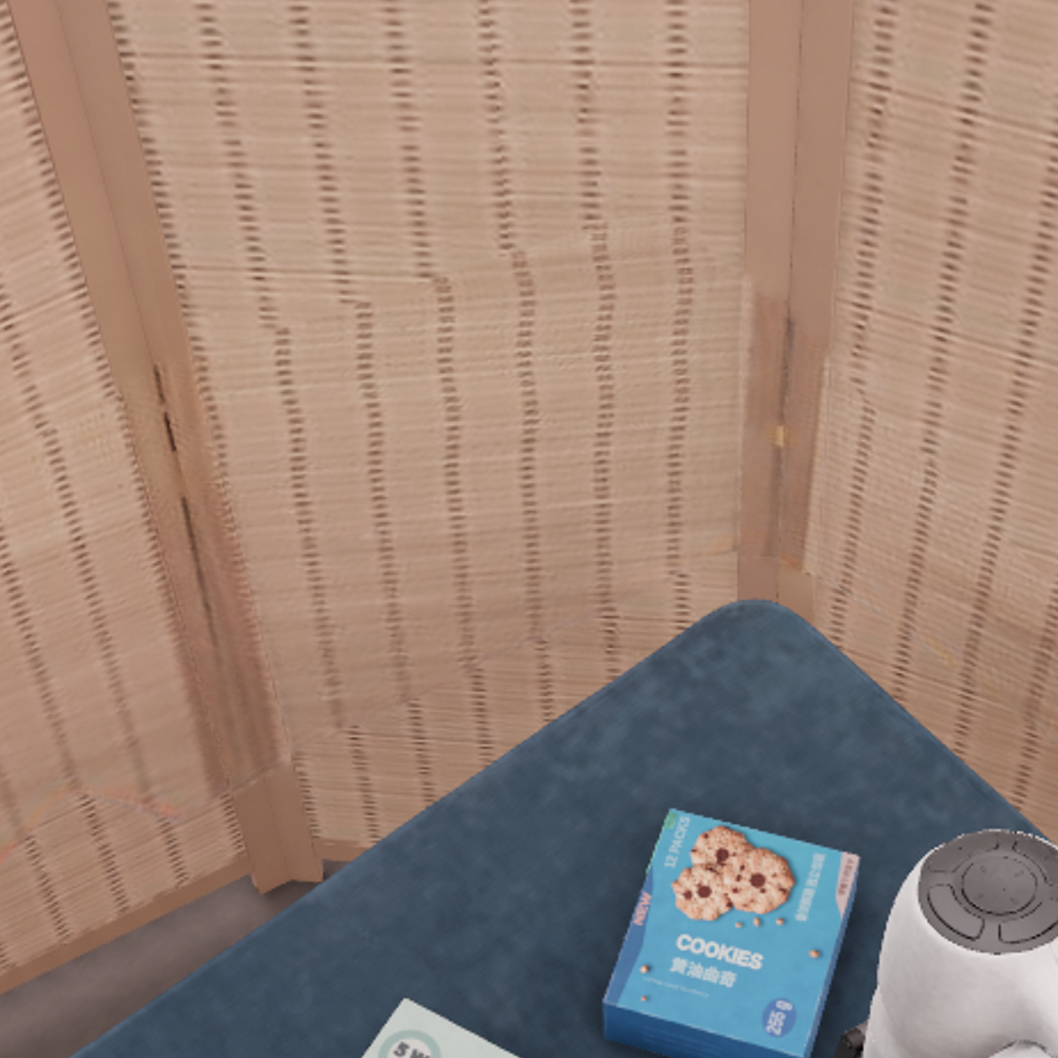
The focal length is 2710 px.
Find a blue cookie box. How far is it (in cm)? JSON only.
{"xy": [711, 965], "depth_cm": 181.4}
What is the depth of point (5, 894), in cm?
254.9
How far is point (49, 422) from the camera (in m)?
2.099
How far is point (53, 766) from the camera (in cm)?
243.5
